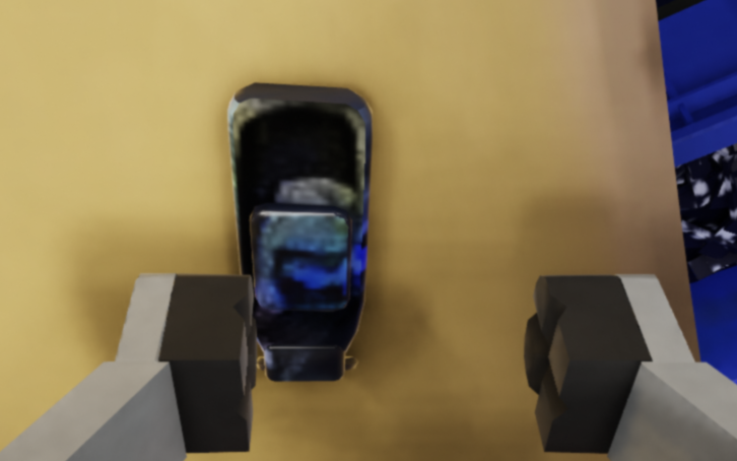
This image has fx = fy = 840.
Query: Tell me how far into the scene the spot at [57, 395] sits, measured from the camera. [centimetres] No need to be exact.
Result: The camera is separated from the spot at [57, 395] by 18 cm.
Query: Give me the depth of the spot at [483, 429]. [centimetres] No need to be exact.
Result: From where the picture was taken, the spot at [483, 429] is about 19 cm away.
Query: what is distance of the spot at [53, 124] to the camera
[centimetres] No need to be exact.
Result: Relative to the camera, the spot at [53, 124] sits at a depth of 13 cm.
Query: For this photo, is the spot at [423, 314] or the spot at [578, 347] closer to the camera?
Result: Between the spot at [423, 314] and the spot at [578, 347], the one that comes first in depth is the spot at [578, 347].
